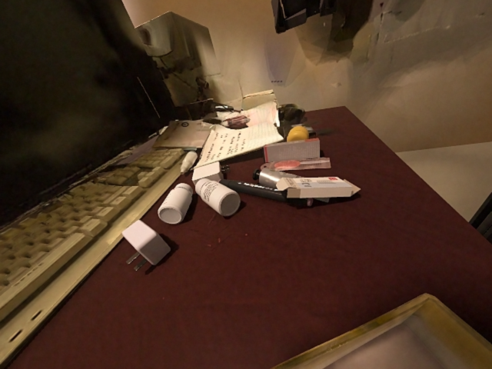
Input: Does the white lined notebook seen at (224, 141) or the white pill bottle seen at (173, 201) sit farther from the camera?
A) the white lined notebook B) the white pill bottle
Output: A) the white lined notebook
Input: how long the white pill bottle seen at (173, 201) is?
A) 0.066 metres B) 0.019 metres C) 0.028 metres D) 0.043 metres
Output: A) 0.066 metres
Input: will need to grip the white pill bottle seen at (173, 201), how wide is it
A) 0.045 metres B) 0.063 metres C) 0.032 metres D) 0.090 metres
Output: C) 0.032 metres
